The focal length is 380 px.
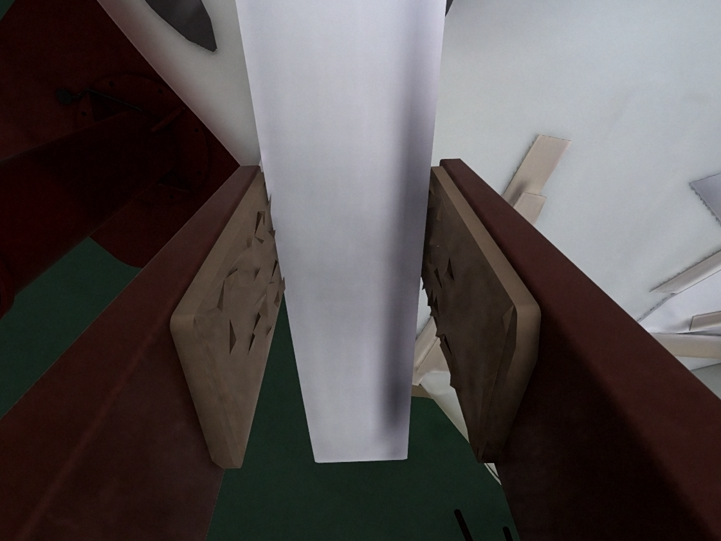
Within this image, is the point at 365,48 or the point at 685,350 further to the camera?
the point at 685,350

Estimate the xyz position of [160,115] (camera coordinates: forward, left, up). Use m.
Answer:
(0.695, 0.381, 0.295)

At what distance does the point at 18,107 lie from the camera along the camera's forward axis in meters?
0.69

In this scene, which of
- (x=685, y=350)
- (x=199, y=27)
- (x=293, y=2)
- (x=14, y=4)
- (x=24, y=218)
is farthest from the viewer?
(x=14, y=4)

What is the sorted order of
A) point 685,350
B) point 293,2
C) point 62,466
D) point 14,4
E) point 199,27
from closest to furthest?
point 62,466 < point 293,2 < point 199,27 < point 685,350 < point 14,4

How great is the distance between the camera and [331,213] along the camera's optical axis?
0.198ft

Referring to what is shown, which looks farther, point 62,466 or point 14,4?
point 14,4

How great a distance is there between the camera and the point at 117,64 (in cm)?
65.4

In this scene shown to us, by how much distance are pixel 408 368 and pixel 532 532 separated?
0.156 feet

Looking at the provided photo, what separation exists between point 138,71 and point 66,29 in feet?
0.41

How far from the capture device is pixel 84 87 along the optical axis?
26.50 inches

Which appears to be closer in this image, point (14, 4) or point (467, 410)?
point (467, 410)

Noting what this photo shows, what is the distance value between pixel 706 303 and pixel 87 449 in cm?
38.5

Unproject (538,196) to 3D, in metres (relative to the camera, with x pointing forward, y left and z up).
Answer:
(0.237, -0.111, 0.046)

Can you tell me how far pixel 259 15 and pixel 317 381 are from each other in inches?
2.67

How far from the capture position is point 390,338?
77 mm

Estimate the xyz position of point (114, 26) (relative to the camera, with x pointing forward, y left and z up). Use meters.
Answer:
(0.623, 0.424, 0.421)

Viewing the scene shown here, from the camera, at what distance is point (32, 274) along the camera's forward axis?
404 millimetres

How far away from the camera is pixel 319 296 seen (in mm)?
70

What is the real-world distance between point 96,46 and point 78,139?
0.25 meters

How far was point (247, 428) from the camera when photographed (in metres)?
0.04

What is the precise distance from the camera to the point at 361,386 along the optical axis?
3.35 inches

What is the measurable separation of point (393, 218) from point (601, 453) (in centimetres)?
4.3
